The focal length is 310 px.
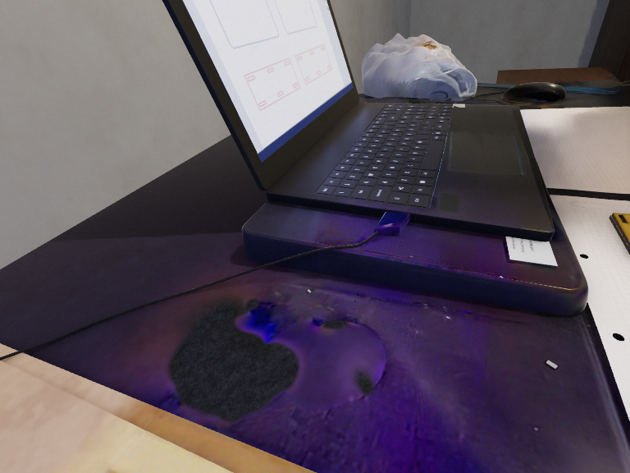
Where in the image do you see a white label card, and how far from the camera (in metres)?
(520, 251), 0.241 metres

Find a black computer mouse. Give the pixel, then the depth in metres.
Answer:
(532,89), 0.591 metres

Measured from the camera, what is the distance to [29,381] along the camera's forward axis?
22.3 cm

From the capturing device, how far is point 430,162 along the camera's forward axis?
1.173ft

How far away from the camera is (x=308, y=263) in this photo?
283 mm

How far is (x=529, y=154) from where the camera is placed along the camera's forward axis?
1.153 ft

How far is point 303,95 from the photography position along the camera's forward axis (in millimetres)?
414

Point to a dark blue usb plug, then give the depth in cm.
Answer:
(393, 224), 27.0 cm

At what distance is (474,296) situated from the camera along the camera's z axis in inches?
9.24

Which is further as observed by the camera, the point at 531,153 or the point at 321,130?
the point at 321,130

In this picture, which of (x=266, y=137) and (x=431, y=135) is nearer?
(x=266, y=137)

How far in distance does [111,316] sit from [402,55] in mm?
768

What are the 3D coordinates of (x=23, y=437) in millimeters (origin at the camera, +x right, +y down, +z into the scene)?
(-177, 122, 190)

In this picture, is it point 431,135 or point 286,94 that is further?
point 431,135

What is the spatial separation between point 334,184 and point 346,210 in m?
0.043

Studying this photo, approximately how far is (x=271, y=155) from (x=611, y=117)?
0.530 metres

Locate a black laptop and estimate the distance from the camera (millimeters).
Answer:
(284, 135), 368 millimeters

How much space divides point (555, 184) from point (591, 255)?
12.6 centimetres

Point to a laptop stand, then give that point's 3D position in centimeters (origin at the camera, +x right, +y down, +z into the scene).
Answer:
(458, 258), at (11.2, 1.7, 24.4)

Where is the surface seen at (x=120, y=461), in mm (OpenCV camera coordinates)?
(-106, 122, 171)

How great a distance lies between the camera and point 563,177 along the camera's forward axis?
35.7 centimetres

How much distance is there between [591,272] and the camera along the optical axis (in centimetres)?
24.0
